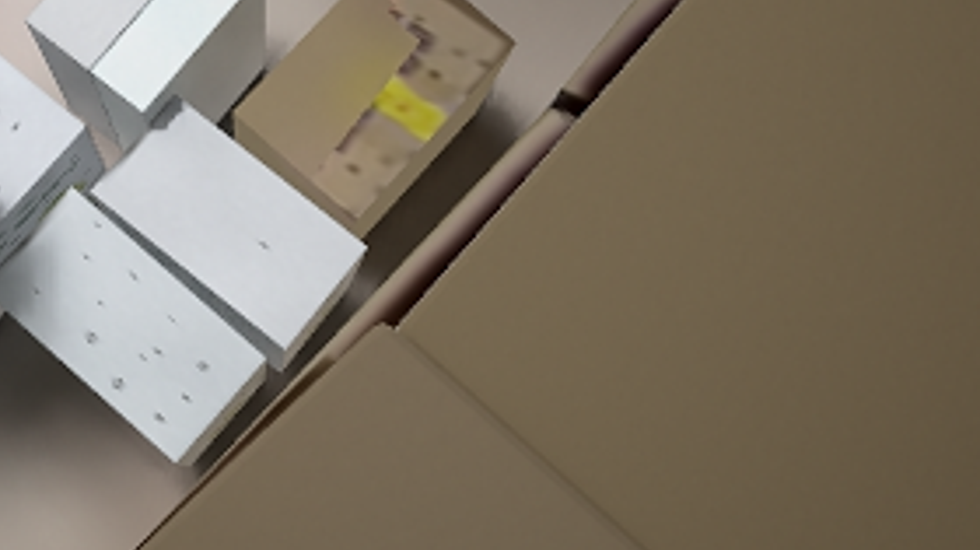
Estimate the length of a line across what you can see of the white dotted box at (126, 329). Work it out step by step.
Physical span: about 6.8 cm
Opposite edges: (83, 377), (174, 277)
Span in the image = sqrt((174 - 83)^2 + (377 - 277)^2) = 135 px
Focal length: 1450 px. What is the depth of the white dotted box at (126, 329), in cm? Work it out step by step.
Depth = focal length * physical span / span in the image = 1450 * 6.8 / 135 = 73.0 cm
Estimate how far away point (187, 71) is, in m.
0.77
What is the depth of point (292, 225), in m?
0.76
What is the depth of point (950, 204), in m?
0.51
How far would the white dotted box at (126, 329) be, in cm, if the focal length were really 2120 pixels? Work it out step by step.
Depth = focal length * physical span / span in the image = 2120 * 6.8 / 135 = 106.8 cm
